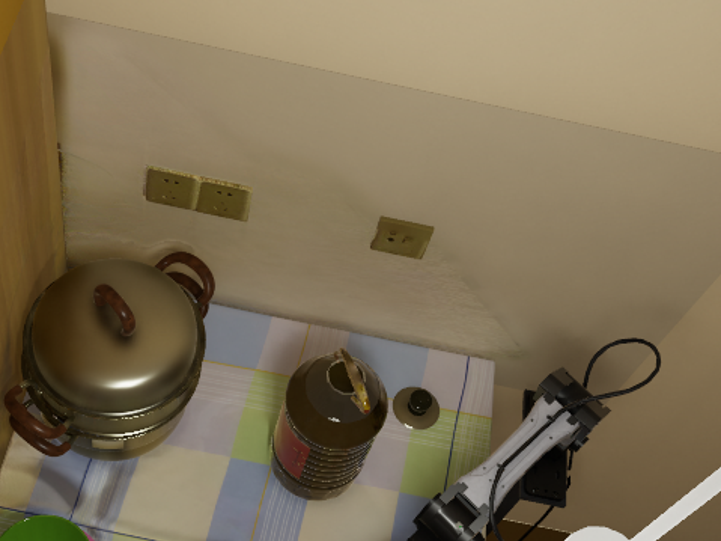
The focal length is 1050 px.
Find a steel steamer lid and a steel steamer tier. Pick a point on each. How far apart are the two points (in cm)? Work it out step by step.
Steel steamer lid: at (101, 317), depth ≈ 157.1 cm
Steel steamer tier: at (136, 422), depth ≈ 160.1 cm
Difference in the image plane ≈ 16.8 cm
Depth difference = 160.1 - 157.1 = 3.0 cm
Total distance = sqrt(difference in the image plane^2 + depth difference^2) = sqrt(16.8^2 + 3.0^2) = 17.1 cm
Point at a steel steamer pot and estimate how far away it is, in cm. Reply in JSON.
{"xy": [115, 445], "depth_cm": 165.8}
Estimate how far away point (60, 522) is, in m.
1.59
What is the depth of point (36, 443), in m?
1.58
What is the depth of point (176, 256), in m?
1.72
